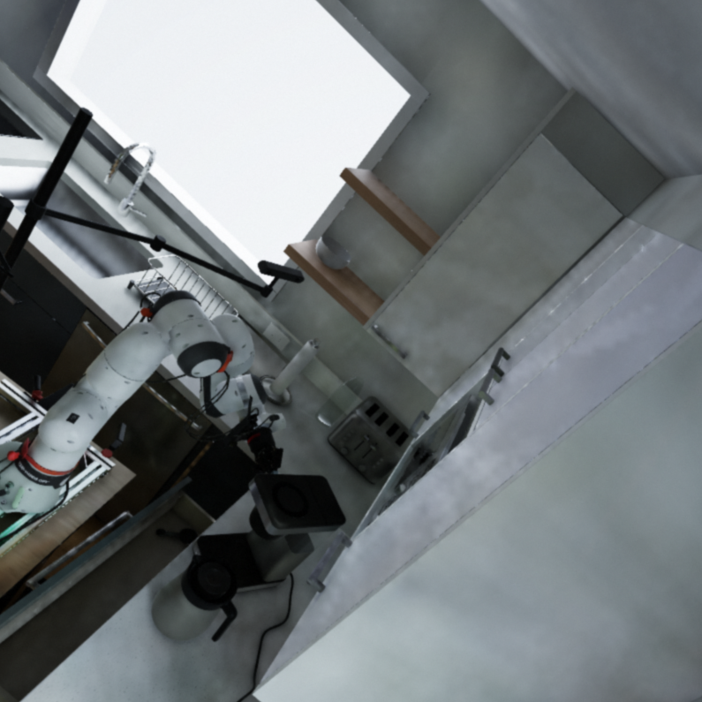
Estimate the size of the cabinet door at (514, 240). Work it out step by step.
Actual size ≈ 90.9 cm
Edge pixels: (398, 360), (580, 174)
Apparent size = √((580 - 398)² + (360 - 174)²) = 260 px
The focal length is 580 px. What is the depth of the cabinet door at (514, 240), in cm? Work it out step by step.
Distance = focal length · actual size / apparent size = 580 · 90.9 / 260 = 202.8 cm
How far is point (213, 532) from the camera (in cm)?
174.3
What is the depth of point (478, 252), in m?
2.071
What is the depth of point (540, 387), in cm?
97.2
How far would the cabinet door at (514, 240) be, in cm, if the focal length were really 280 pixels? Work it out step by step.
Distance = focal length · actual size / apparent size = 280 · 90.9 / 260 = 97.9 cm
